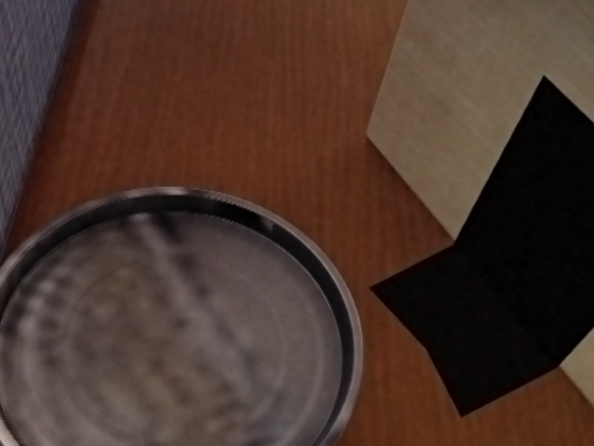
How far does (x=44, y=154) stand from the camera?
221 mm

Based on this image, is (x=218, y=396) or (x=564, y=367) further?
(x=564, y=367)

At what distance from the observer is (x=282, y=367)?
13.1 centimetres

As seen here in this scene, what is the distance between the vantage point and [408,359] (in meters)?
0.194

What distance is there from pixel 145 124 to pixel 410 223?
8.7 cm

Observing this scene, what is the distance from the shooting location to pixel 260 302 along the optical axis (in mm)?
139

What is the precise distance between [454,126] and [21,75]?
0.394 feet

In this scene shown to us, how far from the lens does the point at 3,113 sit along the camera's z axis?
0.197 meters

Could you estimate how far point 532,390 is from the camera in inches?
7.62

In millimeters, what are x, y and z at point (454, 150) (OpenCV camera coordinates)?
(44, -20, 208)

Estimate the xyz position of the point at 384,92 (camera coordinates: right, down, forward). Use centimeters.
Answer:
(2.6, -3.9, 22.8)

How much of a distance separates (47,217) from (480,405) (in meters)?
0.126

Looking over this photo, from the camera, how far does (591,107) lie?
0.165 metres

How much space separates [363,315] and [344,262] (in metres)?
0.018

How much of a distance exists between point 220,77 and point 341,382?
0.484 feet

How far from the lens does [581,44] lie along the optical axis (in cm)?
16.2

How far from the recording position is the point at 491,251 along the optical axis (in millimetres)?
207

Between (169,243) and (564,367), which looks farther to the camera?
(564,367)

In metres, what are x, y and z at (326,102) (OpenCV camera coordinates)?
(0.010, -0.039, 0.252)
